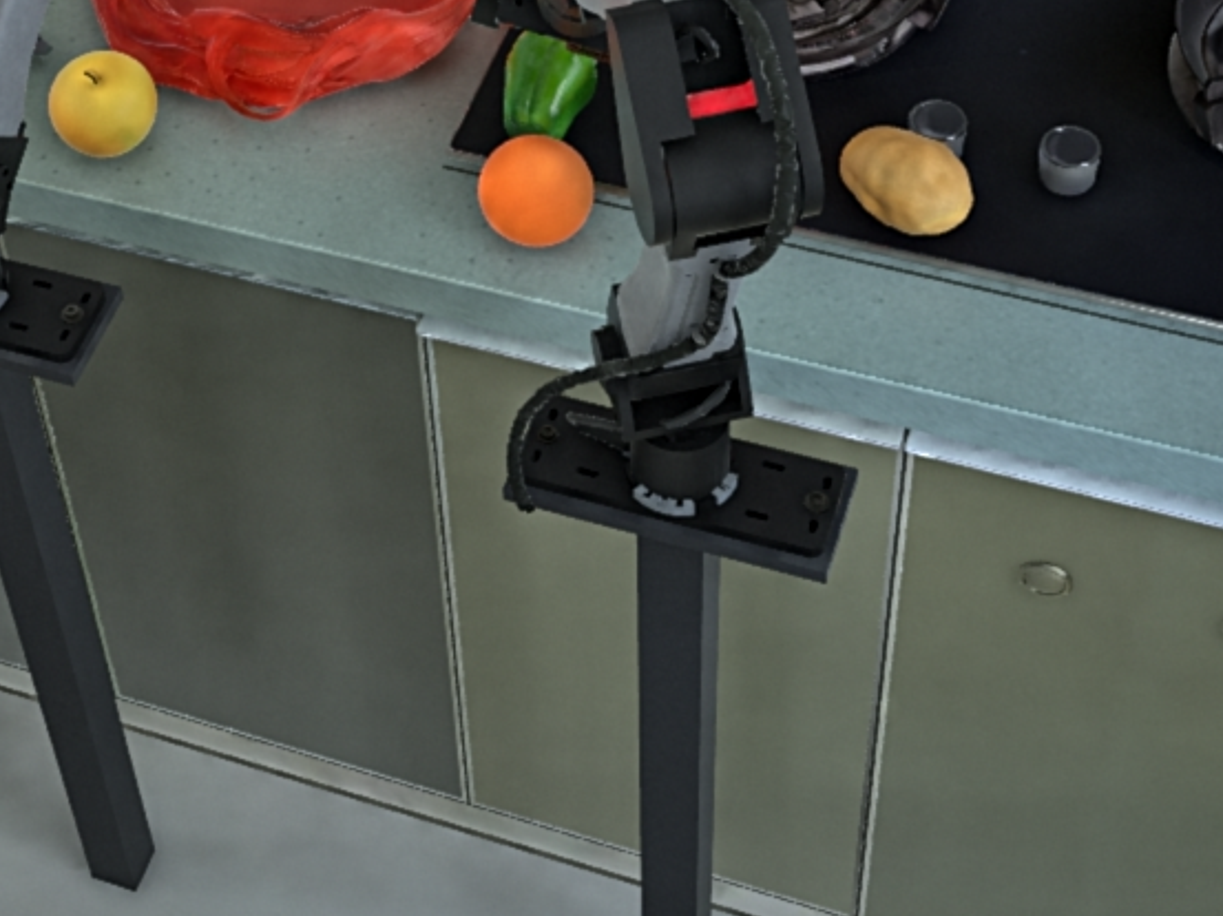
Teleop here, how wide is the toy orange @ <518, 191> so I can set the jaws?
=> Roughly 8 centimeters.
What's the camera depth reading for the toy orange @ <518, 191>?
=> I'd say 183 centimeters.
